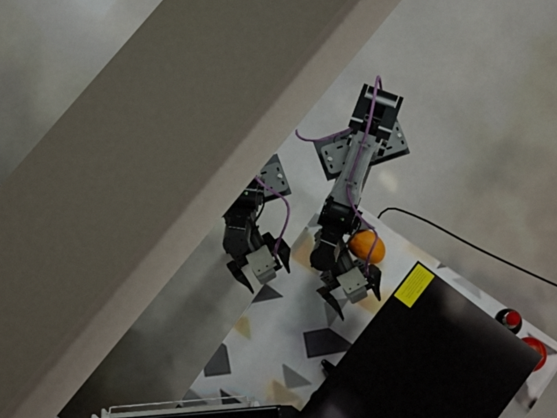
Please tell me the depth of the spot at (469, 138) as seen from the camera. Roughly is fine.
437 cm.

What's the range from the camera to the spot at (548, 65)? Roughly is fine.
443 cm.

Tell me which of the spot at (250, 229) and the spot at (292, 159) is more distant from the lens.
The spot at (292, 159).

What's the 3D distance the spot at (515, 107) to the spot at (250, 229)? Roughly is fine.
140 cm.

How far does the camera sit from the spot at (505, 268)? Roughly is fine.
429 cm.

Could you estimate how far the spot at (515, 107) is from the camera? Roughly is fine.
440 cm.

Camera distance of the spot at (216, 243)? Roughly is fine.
428 cm.

